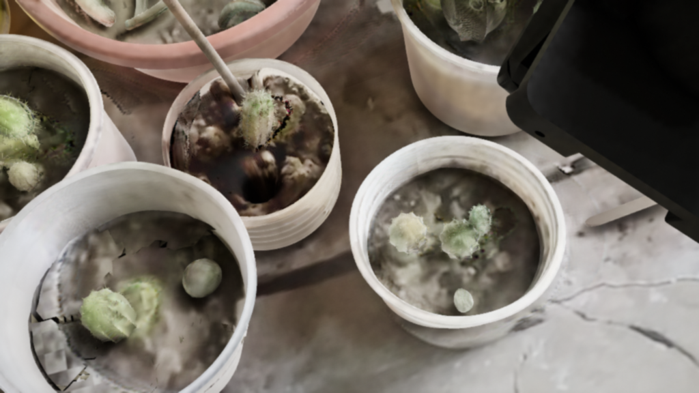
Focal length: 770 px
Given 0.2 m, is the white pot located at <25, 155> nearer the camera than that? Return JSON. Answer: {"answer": false}
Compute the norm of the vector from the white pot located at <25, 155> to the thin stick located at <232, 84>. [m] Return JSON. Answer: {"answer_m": 0.10}
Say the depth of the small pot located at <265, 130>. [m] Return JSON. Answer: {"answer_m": 0.36}
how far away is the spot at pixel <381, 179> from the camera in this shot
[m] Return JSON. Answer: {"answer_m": 0.37}
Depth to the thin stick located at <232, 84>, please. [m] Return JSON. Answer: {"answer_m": 0.37}
